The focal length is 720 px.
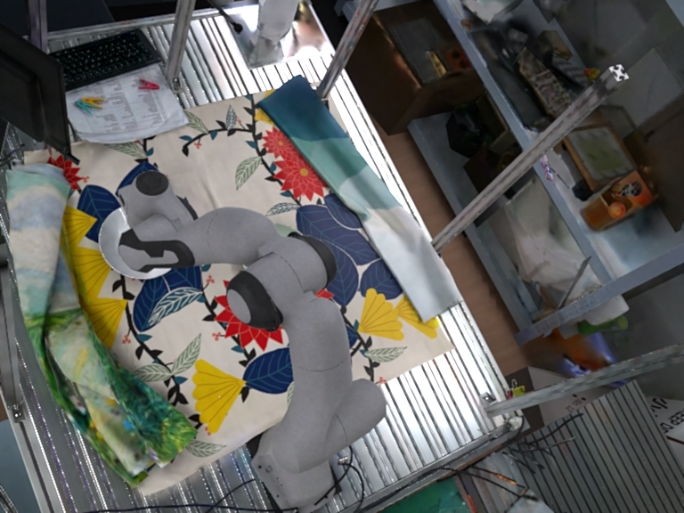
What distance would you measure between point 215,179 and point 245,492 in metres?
0.815

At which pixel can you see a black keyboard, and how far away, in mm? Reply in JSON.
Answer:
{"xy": [115, 48], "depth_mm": 1980}

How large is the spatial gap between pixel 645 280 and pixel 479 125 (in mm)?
1010

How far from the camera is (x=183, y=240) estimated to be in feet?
4.555

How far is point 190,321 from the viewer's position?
5.820ft

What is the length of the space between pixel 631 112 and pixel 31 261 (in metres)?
2.085

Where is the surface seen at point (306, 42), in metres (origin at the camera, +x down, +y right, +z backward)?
(-0.659, -0.108, -2.216)

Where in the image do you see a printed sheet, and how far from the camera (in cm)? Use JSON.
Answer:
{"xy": [119, 103], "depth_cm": 193.2}

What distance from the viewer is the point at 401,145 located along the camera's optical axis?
3150 millimetres

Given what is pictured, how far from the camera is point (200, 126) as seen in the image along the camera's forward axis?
199.6 centimetres

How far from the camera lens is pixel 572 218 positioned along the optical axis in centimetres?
249.0

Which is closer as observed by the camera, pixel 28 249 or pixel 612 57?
pixel 28 249

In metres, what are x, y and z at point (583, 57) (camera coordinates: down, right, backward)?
(-0.771, 0.937, -2.789)

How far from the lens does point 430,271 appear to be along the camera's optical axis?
2028 millimetres

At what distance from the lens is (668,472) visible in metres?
2.118

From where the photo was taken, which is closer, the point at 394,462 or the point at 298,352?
the point at 298,352

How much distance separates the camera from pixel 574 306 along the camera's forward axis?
102.58 inches

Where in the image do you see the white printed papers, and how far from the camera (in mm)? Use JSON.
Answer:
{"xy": [130, 139], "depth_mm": 1896}

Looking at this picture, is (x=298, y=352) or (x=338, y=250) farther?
(x=338, y=250)

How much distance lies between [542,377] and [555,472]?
0.614 m
